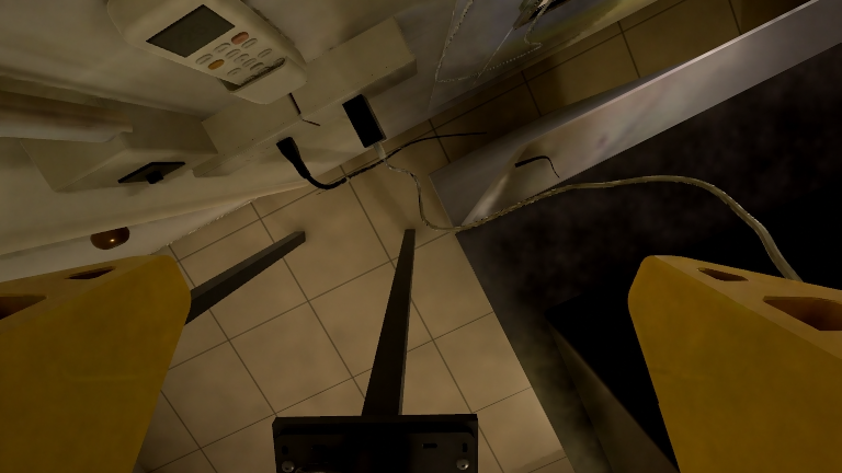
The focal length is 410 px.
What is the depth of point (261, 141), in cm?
39.7
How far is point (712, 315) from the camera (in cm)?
6.4
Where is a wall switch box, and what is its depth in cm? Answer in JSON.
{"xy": [171, 152], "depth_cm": 31.1}
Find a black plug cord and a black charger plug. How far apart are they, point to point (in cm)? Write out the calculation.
Black plug cord: pixel (289, 152), depth ≈ 42.7 cm
Black charger plug: pixel (368, 130), depth ≈ 40.8 cm
Difference across the image ≈ 8.7 cm
Depth difference = 42.7 − 40.8 = 1.9 cm
Straight-line distance = √(difference across the image² + depth difference²) = √(8.7² + 1.9²) = 8.9 cm
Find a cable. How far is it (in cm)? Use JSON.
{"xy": [791, 274], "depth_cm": 14.3}
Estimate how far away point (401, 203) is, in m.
1.662
